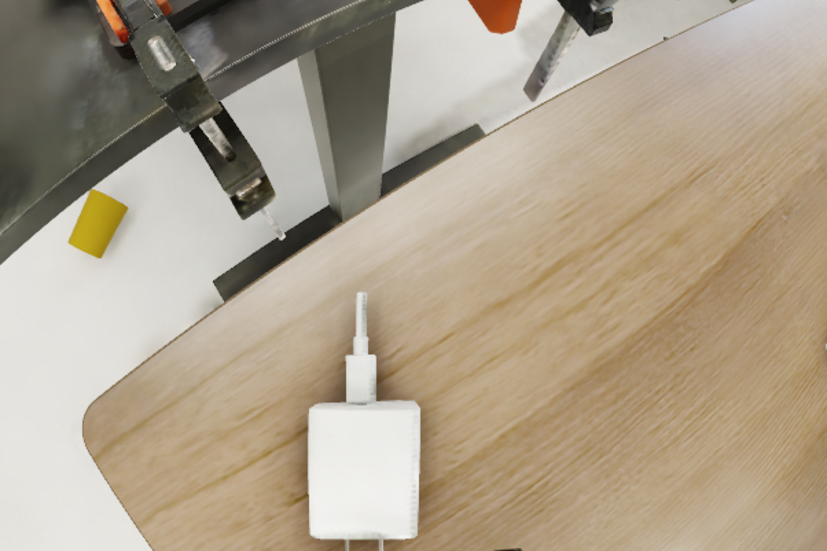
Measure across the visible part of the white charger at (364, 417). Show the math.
Actual size ≈ 8.8 cm
Edge pixels: (364, 292), (364, 538)
Size in pixels = 538 − 292 = 246 px
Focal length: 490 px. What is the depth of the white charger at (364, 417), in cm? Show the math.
Depth = focal length × actual size ÷ size in pixels = 490 × 8.8 ÷ 246 = 17.5 cm
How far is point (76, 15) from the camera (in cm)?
19.3
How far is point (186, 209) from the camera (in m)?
0.91
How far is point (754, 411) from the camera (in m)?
0.19
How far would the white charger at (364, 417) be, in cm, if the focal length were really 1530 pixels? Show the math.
Depth = focal length × actual size ÷ size in pixels = 1530 × 8.8 ÷ 246 = 54.7 cm
